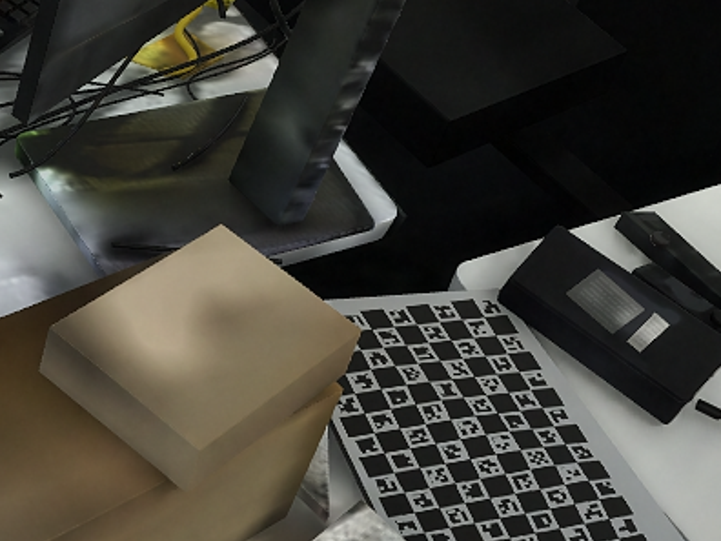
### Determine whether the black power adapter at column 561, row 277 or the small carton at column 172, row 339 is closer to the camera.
Should be the small carton.

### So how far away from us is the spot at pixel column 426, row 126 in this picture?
2.46 m or so.

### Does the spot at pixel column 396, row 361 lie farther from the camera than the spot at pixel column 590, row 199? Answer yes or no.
no

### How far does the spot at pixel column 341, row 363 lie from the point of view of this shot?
Roughly 1.19 m.

